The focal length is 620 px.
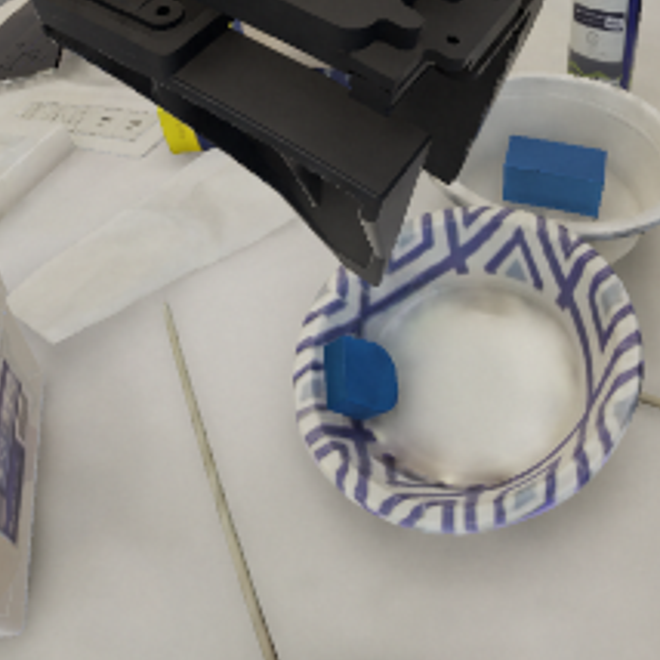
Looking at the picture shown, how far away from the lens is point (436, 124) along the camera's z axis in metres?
0.19

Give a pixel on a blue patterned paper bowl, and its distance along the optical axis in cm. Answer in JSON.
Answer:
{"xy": [479, 365], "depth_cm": 28.2}

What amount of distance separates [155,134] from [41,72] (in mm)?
256

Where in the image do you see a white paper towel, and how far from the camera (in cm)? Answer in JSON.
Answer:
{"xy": [60, 291], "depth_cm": 36.9}

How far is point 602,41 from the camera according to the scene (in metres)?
0.36

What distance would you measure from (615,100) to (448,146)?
0.21m

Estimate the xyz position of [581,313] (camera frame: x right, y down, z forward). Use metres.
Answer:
(0.111, -0.007, 0.258)

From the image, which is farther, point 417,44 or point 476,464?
point 476,464

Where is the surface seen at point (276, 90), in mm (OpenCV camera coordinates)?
(-10, -49, 119)

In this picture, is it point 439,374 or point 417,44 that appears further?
point 439,374

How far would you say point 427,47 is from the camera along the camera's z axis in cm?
10.3

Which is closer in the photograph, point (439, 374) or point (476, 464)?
point (476, 464)

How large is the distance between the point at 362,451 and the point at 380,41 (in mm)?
188

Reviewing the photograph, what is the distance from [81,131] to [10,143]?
6.7cm

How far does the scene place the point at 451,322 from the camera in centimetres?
29.7

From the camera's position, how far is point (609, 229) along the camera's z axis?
0.26 m

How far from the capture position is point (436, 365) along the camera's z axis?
0.29 m

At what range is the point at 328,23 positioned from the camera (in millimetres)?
96

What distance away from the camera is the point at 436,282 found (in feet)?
0.99
